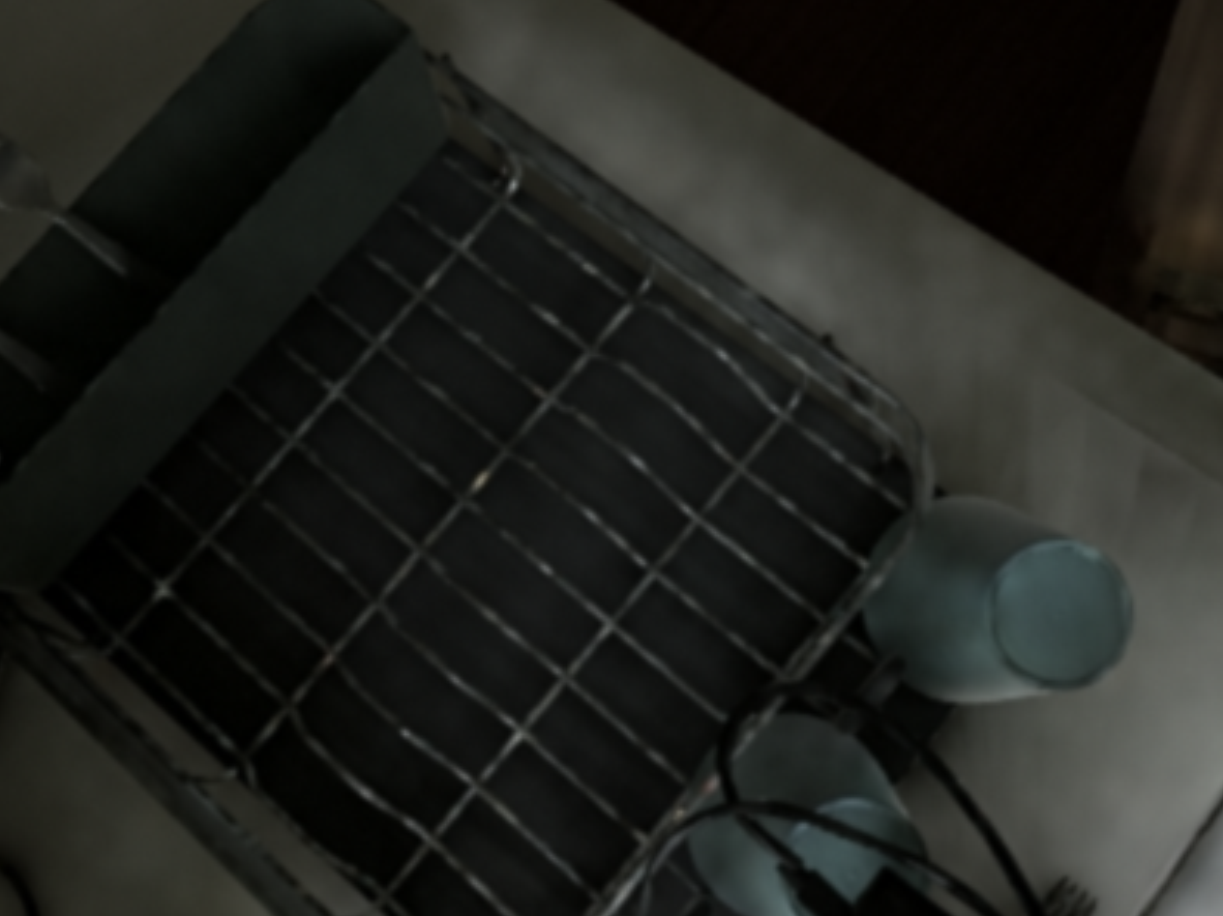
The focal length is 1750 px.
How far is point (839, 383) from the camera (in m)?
0.776
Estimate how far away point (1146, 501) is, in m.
0.799
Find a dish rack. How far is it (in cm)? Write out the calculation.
Position in the image: (228, 839)
Edges: (229, 873), (753, 288)
Apparent span = sqrt((753 - 229)^2 + (873 - 288)^2) = 785 px
Physical span ≈ 34.1 cm
Depth = focal length * physical span / apparent span = 1750 * 34.1 / 785 = 76.0 cm
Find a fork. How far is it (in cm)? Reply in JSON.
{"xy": [4, 175], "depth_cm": 74.4}
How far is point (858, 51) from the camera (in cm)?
189.2
